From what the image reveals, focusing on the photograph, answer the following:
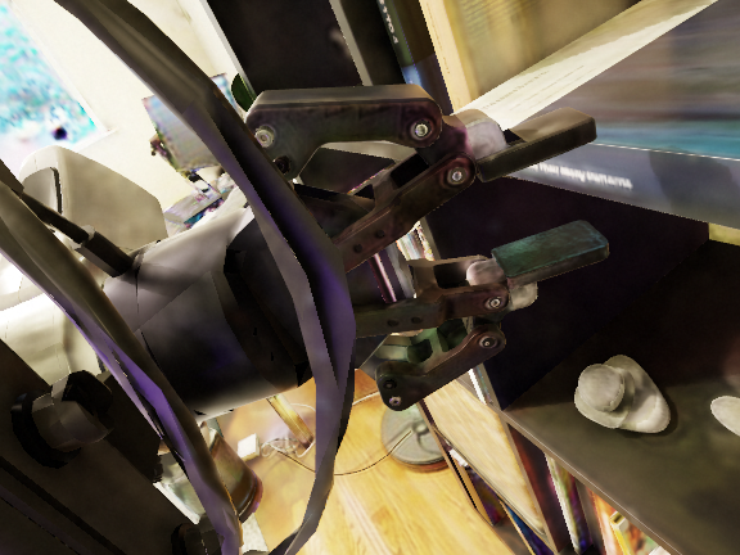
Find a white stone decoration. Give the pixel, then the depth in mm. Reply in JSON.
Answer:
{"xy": [646, 392], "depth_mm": 485}

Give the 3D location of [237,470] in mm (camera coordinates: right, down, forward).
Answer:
(-434, 628, 1462)

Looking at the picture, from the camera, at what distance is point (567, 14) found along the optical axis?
30.6 cm

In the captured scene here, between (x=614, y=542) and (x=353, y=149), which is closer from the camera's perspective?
(x=353, y=149)

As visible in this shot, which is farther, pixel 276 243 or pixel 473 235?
pixel 473 235

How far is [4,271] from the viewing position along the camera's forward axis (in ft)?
0.541

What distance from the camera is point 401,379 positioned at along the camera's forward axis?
0.621 feet

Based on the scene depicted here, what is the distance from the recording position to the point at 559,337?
55.6 centimetres

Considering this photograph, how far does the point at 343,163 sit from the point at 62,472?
2.201 feet

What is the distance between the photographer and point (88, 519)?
103mm

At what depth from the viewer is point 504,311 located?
181 millimetres

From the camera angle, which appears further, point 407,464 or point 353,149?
point 407,464

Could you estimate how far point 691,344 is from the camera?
0.522m

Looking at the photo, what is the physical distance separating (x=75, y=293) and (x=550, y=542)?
848 mm

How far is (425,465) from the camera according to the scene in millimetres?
1369

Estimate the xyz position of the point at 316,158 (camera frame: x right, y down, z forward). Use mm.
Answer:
(-84, -186, 710)

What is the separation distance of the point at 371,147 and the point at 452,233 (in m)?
0.110

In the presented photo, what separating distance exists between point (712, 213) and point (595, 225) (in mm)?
399
